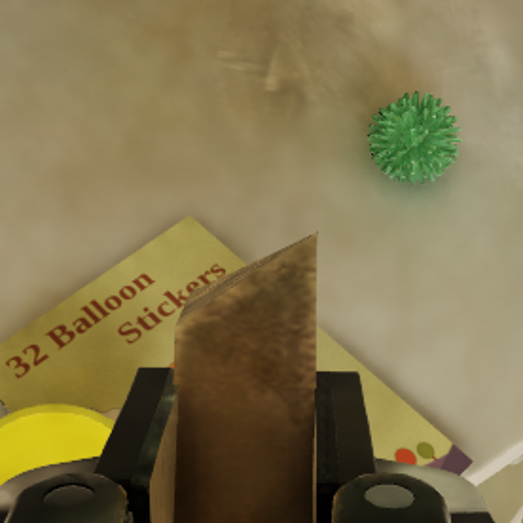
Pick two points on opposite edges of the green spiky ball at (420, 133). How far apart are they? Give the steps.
Actual size ≈ 3.7 cm
Opposite edges: (377, 166), (448, 113)
Size in the image = √((448 − 377)² + (166 − 113)²) = 89 px
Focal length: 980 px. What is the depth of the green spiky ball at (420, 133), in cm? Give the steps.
Distance from the camera = focal length × actual size / size in the image = 980 × 3.7 / 89 = 40.7 cm
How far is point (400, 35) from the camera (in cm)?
47.7
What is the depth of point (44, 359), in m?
0.343
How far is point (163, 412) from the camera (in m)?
0.128
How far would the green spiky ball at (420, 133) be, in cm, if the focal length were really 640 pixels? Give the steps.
Distance from the camera = focal length × actual size / size in the image = 640 × 3.7 / 89 = 26.6 cm
